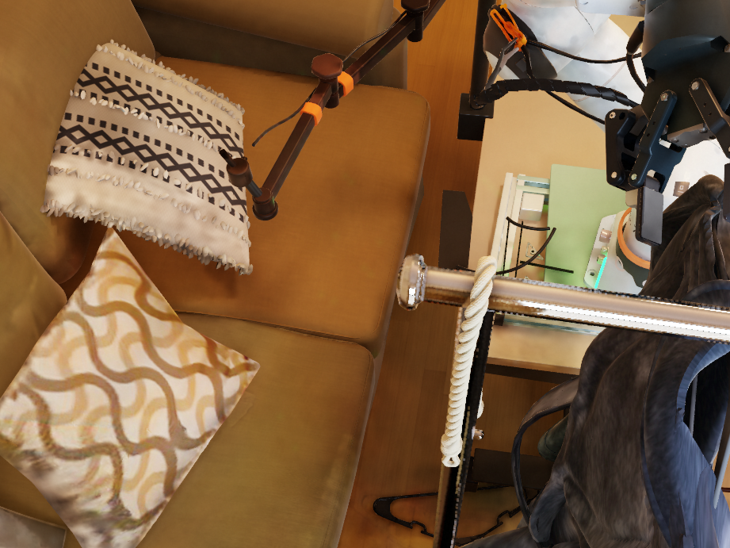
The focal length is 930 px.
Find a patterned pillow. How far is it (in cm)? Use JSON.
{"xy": [120, 396], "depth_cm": 157.1}
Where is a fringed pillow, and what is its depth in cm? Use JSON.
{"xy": [156, 131], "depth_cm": 189.3}
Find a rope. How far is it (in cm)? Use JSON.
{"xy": [479, 291], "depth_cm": 54.6}
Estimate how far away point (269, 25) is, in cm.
215.2
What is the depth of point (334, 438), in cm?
179.3
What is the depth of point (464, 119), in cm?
187.6
